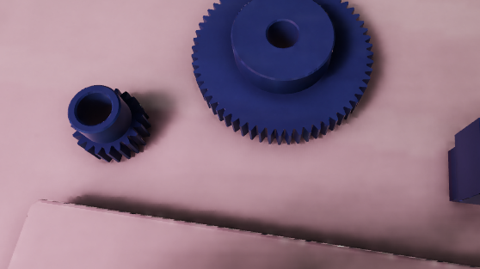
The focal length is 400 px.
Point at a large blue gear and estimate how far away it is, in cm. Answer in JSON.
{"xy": [311, 52], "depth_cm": 12.7}
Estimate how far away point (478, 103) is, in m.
0.143
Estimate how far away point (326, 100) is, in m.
0.132
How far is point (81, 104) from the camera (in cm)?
12.2
